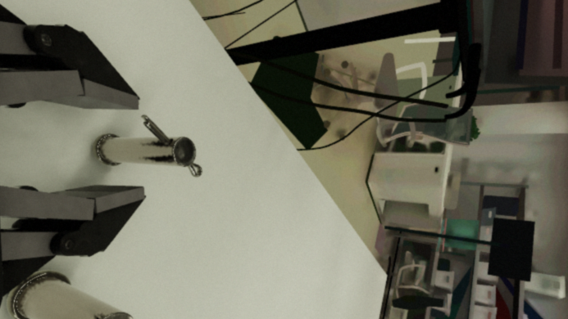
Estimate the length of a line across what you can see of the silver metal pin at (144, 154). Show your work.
Physical size ≈ 1.3 cm
Edge pixels: (144, 137), (144, 164)
Size in the image = 164 - 137 = 27 px
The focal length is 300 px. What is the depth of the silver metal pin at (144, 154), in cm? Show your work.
Distance from the camera = focal length * physical size / size in the image = 300 * 1.3 / 27 = 14.4 cm
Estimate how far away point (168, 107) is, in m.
0.200
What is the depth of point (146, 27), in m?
0.181
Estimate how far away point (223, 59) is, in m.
0.238
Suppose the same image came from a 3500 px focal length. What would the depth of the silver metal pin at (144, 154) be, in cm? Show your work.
Distance from the camera = focal length * physical size / size in the image = 3500 * 1.3 / 27 = 168.5 cm
